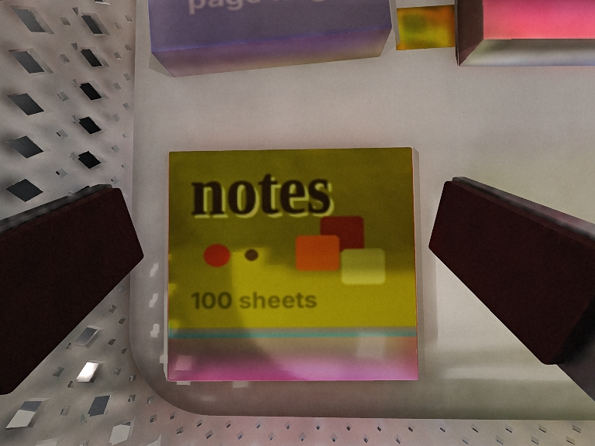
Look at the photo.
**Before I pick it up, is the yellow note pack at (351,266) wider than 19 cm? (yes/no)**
no

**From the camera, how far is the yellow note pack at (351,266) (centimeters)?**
about 7.8 cm

